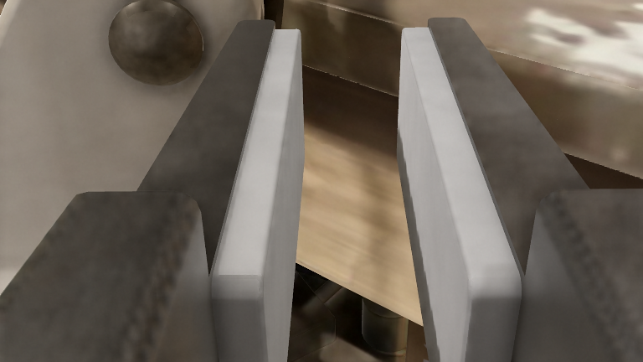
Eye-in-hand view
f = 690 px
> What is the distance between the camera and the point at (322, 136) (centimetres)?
roughly 22.7 centimeters
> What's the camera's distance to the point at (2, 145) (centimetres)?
roughly 11.5 centimeters
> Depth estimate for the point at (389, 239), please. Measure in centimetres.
roughly 23.2 centimeters
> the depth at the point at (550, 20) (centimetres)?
roughly 14.7 centimeters
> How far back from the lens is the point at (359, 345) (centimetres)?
roughly 112.9 centimeters
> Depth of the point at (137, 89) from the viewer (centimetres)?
roughly 11.2 centimeters
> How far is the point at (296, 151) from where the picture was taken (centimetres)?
roughly 7.2 centimeters
